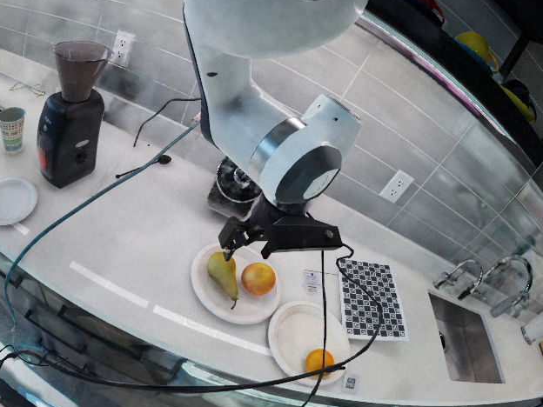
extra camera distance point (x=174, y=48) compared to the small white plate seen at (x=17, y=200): 23 centimeters.
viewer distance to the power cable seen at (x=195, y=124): 68 centimeters.
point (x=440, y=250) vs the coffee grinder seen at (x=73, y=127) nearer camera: The coffee grinder seen at (x=73, y=127).
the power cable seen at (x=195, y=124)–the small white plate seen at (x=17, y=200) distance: 50 centimeters.
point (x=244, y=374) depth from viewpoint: 49 centimeters.
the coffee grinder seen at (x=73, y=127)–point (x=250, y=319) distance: 57 centimeters.
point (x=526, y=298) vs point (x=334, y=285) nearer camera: Point (x=334, y=285).
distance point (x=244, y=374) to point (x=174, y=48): 86 centimeters.
